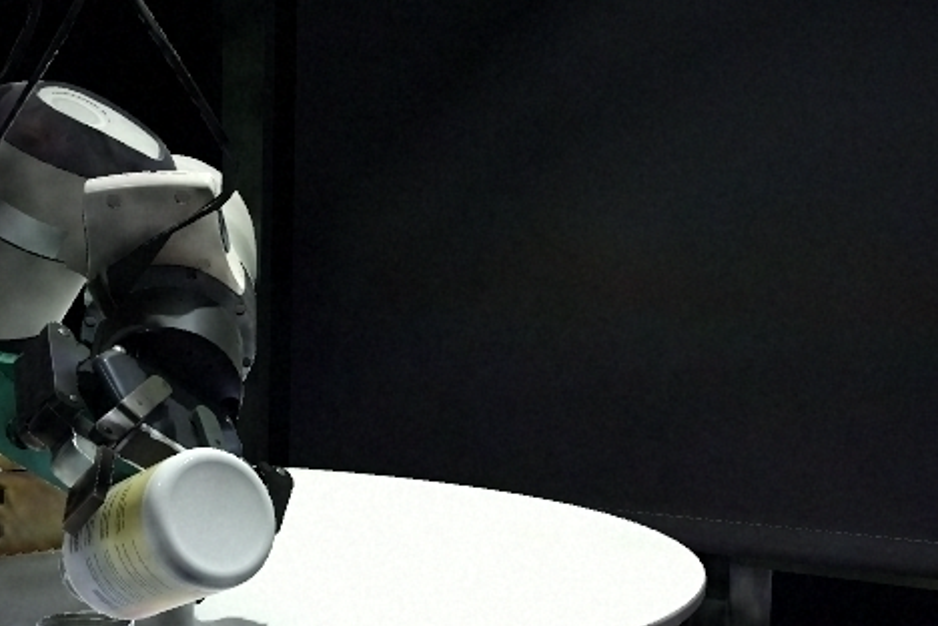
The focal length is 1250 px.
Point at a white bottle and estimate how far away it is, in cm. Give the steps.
Position in the image: (197, 528)
Endpoints: (134, 475), (196, 599)
Size in pixels = sqrt((196 - 134)^2 + (599 - 475)^2) = 139 px
Real size ≈ 5.4 cm
Distance = focal length * real size / size in pixels = 1250 * 5.4 / 139 = 48.6 cm
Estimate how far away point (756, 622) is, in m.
1.800
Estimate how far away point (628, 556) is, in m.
0.863
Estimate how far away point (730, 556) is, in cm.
169.7
